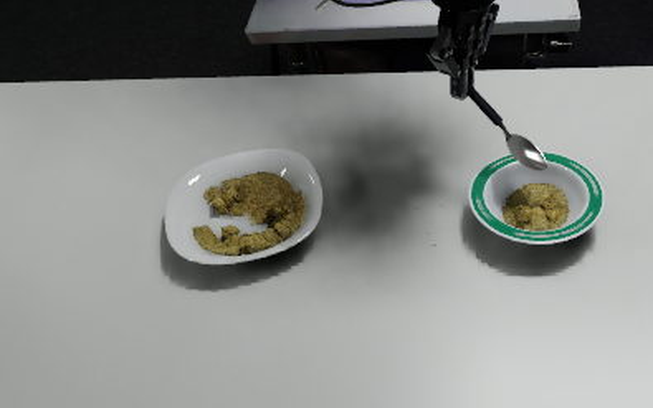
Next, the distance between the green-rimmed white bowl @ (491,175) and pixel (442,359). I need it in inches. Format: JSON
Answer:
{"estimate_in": 10.4}
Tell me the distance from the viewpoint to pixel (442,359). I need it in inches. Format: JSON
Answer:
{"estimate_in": 30.2}
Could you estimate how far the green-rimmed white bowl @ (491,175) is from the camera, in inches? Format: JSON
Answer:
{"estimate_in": 35.3}
